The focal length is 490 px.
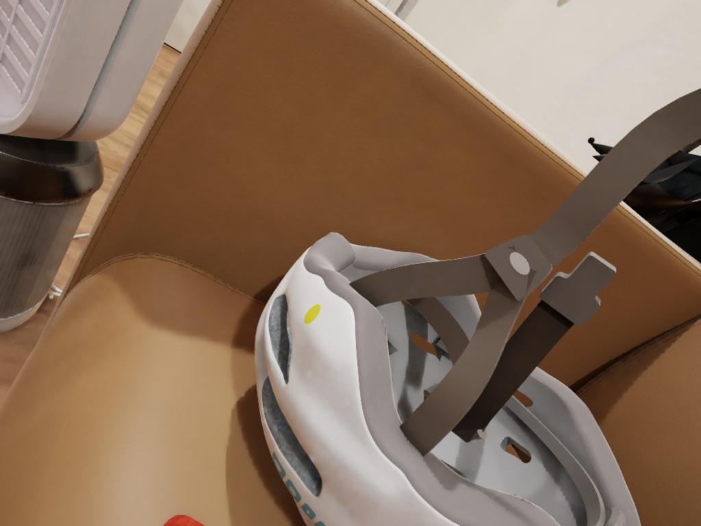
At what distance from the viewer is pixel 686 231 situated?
2.043 feet

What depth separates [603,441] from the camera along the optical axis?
31.4 cm

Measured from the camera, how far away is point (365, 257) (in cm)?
33.4

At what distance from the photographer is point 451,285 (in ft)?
0.696

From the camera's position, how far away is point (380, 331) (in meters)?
0.226

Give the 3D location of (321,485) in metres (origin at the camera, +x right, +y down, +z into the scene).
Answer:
(-0.013, 0.101, 0.225)

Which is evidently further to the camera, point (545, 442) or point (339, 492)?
point (545, 442)

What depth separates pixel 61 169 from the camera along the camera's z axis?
1.998 feet

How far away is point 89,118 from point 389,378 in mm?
518

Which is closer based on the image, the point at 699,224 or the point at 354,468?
the point at 354,468

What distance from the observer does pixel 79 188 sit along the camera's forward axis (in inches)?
25.20

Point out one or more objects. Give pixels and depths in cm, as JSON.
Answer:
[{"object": "bike helmet", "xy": [348, 337], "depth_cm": 21.5}]

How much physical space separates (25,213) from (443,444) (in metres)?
0.566

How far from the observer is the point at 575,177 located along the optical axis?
0.403 metres

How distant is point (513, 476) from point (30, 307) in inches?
29.11

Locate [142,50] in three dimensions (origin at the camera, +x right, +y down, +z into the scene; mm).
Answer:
(-228, -234, 544)

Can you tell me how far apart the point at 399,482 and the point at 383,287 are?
84 millimetres
